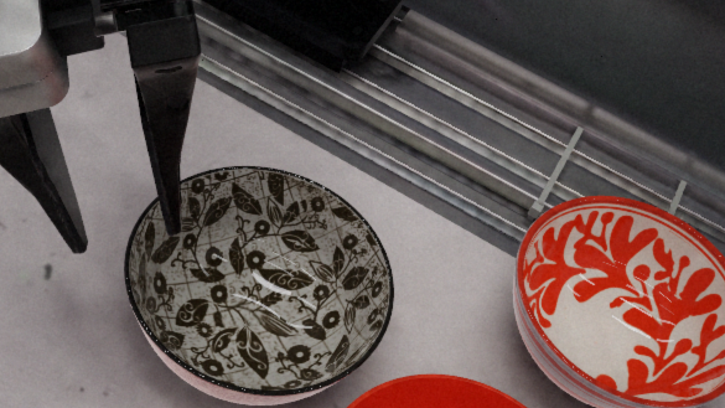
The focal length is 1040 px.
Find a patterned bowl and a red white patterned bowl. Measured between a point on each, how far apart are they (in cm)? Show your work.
Patterned bowl: pixel (221, 314), depth: about 49.4 cm
Red white patterned bowl: pixel (615, 316), depth: about 52.8 cm
Gap in the image plane: about 19.8 cm
Depth gap = 52.8 - 49.4 = 3.4 cm
Straight-line distance = sqrt(gap in the image plane^2 + depth gap^2) = sqrt(19.8^2 + 3.4^2) = 20.1 cm
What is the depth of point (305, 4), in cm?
60.7
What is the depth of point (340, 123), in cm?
60.9
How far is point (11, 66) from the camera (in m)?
0.247
